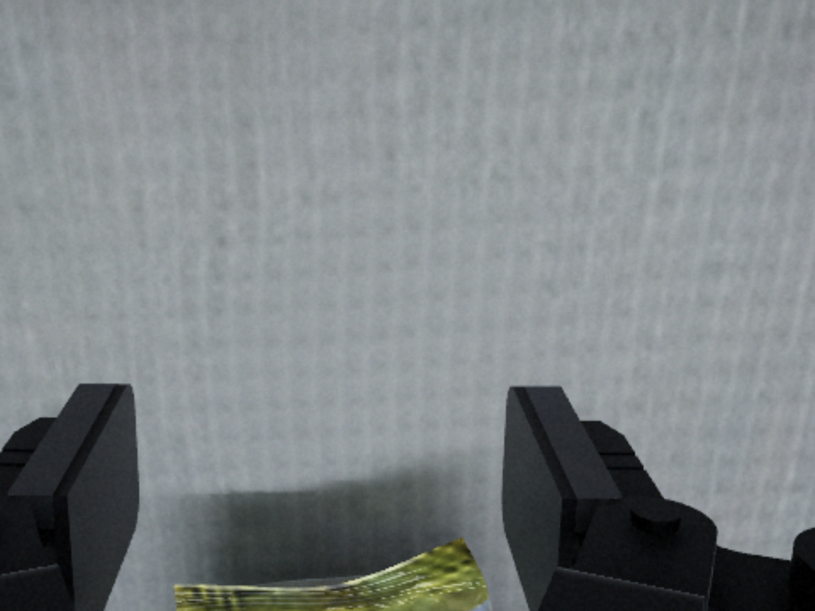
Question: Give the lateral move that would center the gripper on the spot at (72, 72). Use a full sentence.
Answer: The lateral shift required before the jaws line up with the spot at (72, 72) is 67 mm left.

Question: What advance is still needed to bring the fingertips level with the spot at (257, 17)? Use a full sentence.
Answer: The approach-axis offset between the TCP and the spot at (257, 17) is 152 mm.

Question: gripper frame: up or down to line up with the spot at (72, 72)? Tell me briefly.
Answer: Go up.

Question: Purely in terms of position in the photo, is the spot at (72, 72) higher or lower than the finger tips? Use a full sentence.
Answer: In the photo, the spot at (72, 72) appears higher than the finger tips.

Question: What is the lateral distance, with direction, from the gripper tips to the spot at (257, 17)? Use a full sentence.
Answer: Seen from the wrist camera, the spot at (257, 17) is offset from the fingertips by 18 mm left.

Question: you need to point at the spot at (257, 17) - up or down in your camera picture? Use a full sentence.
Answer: Seen from the hand camera, aiming at the spot at (257, 17) calls for a shift up.

